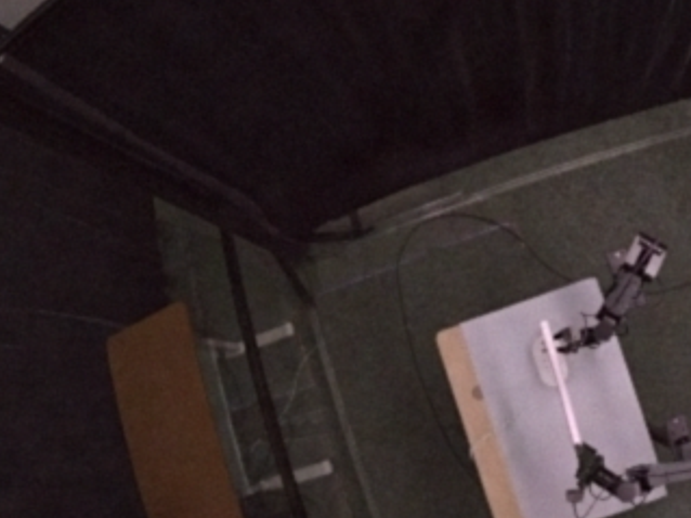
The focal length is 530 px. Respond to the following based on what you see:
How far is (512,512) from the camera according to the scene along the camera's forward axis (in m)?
1.59

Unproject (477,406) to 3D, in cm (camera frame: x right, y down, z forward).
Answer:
(44.5, 49.9, 171.9)

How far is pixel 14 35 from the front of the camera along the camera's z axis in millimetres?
954

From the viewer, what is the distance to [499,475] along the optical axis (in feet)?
5.37

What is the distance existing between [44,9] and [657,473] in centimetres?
183.3

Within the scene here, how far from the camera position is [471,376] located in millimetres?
1751

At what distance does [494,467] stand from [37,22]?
6.001ft

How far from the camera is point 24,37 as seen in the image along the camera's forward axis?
980 millimetres

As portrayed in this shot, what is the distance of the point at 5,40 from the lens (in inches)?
38.62

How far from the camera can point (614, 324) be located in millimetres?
1328

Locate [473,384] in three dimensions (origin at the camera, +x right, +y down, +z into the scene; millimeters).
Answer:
(433, 427, 1741)

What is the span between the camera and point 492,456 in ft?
5.45
